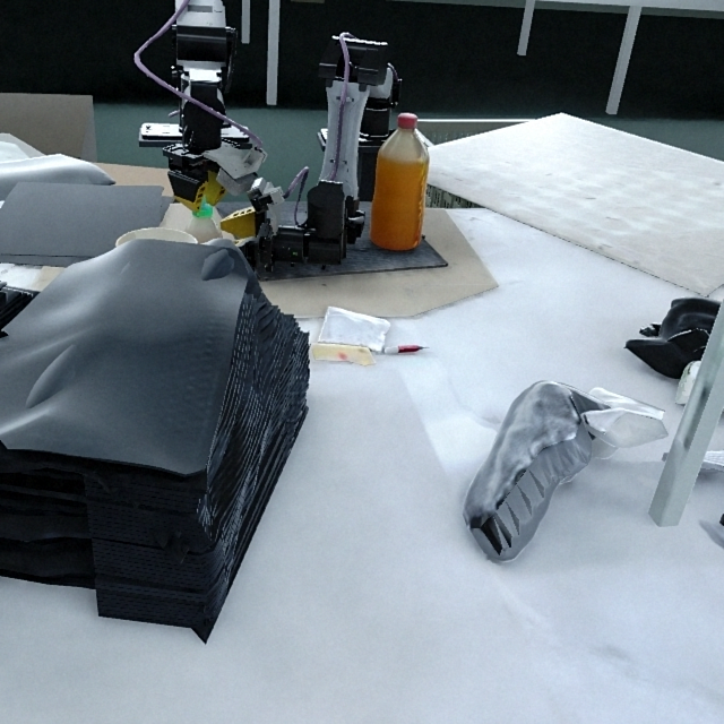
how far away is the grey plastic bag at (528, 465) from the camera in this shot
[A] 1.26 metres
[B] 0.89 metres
B
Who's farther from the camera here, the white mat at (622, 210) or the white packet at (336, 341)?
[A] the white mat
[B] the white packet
A
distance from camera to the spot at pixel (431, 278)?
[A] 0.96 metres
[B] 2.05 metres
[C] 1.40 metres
C
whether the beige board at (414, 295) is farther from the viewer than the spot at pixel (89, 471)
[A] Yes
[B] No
A
